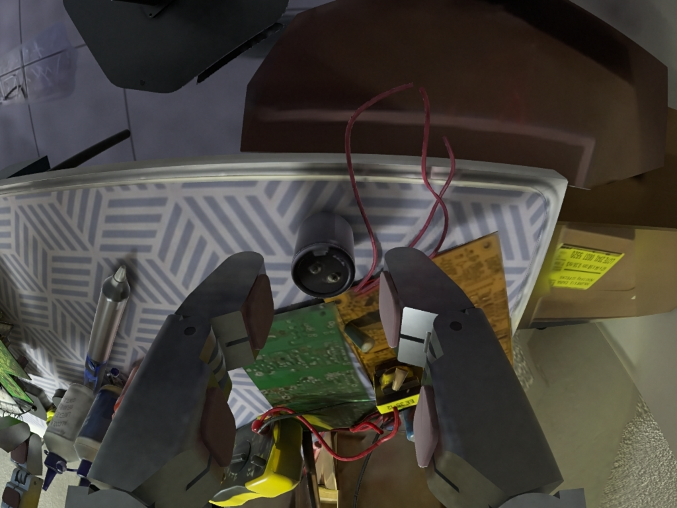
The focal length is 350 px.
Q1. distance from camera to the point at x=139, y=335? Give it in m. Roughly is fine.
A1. I'd estimate 0.27 metres.

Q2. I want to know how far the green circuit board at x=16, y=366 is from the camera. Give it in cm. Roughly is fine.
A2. Close to 25 centimetres.

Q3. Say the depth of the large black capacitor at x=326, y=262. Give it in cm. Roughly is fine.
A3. The depth is 18 centimetres.

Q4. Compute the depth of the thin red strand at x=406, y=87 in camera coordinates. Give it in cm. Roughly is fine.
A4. About 14 centimetres.

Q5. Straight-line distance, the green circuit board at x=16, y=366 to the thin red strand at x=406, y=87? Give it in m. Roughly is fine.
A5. Around 0.44 metres, point to point.

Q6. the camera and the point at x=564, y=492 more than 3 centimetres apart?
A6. Yes

